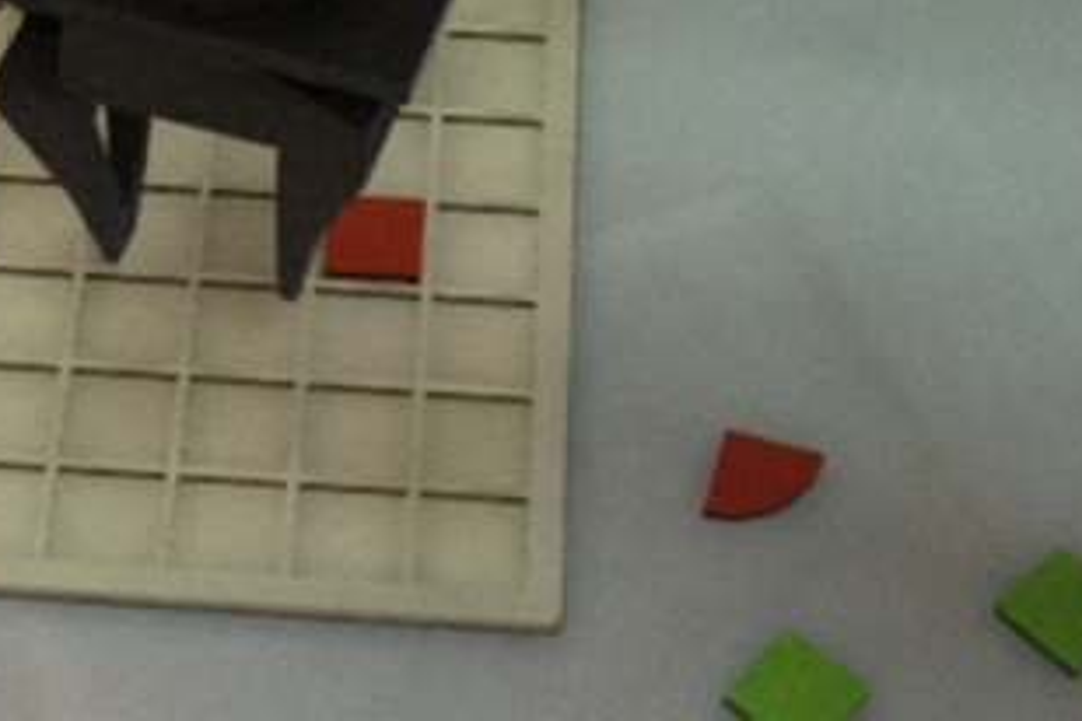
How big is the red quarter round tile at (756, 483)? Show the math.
Actual span ~ 2.2 cm
Edges: (714, 473), (804, 495)
Apparent span = sqrt((804 - 714)**2 + (495 - 473)**2) = 93 px
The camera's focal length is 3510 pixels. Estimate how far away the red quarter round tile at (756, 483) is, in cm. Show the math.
Depth = focal length * actual span / apparent span = 3510 * 2.2 / 93 = 83.0 cm
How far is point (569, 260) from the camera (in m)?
0.893
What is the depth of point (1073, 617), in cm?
82.8
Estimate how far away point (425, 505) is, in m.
0.850
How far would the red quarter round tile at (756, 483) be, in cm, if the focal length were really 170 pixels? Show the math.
Depth = focal length * actual span / apparent span = 170 * 2.2 / 93 = 4.0 cm
